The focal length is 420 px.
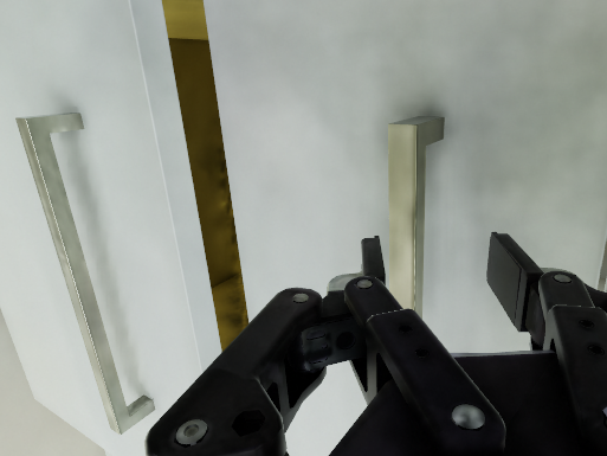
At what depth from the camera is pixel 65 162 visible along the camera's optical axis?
1.035 feet

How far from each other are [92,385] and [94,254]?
16.5 centimetres

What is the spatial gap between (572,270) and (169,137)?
218mm

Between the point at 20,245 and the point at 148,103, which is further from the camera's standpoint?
the point at 20,245

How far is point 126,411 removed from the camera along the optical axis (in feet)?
1.11

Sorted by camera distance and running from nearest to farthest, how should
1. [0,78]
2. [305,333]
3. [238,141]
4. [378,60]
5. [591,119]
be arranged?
[305,333] < [591,119] < [378,60] < [238,141] < [0,78]

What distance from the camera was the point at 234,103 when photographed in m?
0.26

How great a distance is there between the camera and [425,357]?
0.266 ft

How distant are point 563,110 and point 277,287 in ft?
0.65

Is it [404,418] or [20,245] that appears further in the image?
[20,245]

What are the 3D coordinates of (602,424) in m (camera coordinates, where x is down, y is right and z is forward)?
(0.032, 0.049, 0.062)

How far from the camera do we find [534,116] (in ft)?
0.51

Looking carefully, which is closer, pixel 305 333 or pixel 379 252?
pixel 305 333

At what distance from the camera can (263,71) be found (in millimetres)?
236

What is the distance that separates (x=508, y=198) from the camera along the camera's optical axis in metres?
0.17

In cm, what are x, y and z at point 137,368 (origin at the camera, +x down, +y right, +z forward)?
(11.2, -12.9, 35.6)

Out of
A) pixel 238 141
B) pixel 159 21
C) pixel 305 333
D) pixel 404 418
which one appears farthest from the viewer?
pixel 238 141

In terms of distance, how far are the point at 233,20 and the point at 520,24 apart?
0.500 feet

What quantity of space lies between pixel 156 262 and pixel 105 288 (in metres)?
0.08

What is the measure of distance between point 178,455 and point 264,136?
0.655ft

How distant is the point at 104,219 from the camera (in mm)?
309

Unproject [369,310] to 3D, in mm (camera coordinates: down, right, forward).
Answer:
(21, 17, 106)

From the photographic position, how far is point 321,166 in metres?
0.23
